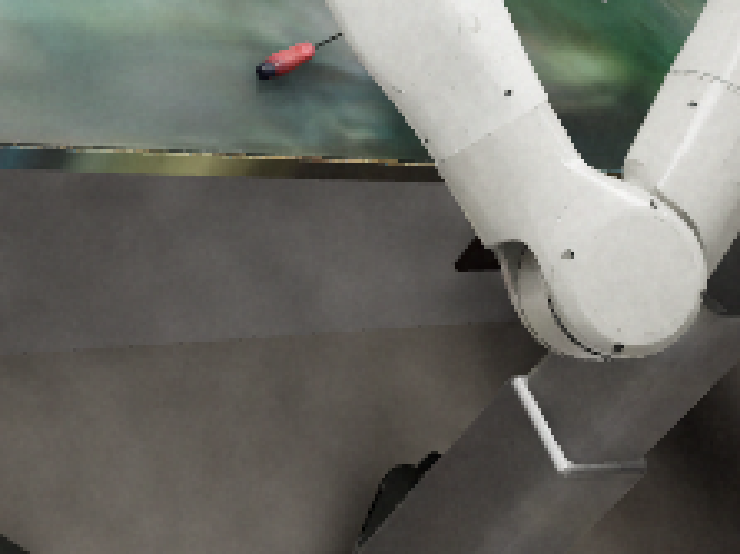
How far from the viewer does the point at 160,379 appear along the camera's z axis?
2.33 metres

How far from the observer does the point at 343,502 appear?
234.9cm

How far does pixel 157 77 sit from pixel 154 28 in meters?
0.06

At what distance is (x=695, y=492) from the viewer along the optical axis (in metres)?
2.74

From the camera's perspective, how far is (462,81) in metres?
1.09

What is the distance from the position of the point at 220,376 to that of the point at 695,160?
1347 mm

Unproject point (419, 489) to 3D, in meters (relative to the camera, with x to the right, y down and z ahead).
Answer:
(0.048, 0.207, 1.739)

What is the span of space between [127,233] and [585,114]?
38.25 inches

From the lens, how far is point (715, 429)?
2882 millimetres

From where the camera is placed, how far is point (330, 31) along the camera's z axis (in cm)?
155.1

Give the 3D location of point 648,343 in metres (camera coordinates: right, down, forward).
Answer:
(0.171, 0.040, 1.096)

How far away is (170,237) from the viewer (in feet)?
8.30

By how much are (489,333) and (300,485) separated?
21.01 inches

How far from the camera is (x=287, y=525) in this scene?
7.451ft

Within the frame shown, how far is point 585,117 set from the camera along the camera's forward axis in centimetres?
167.6

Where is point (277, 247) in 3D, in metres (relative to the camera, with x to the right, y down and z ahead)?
(-0.134, -0.042, 2.631)
